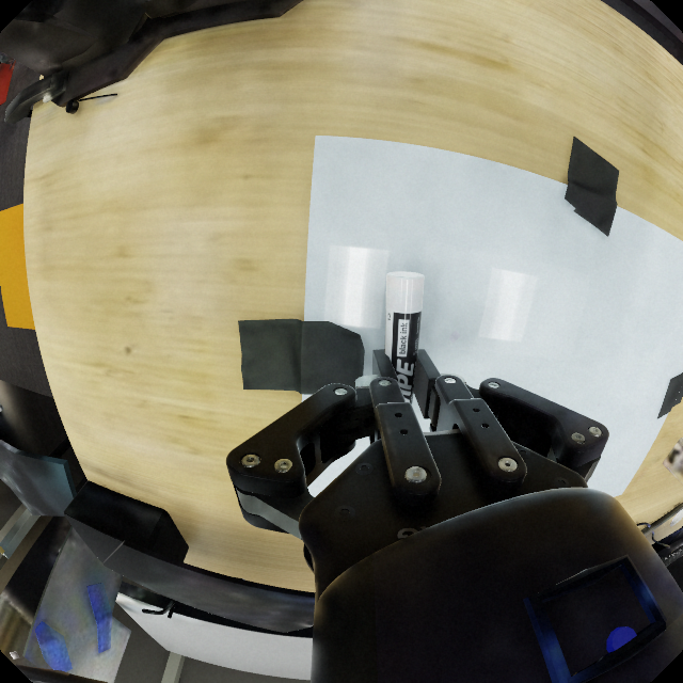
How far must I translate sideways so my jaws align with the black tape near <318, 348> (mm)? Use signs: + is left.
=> 45
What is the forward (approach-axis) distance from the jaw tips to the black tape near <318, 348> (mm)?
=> 17
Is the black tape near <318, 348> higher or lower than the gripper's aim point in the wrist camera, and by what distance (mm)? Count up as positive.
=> 4
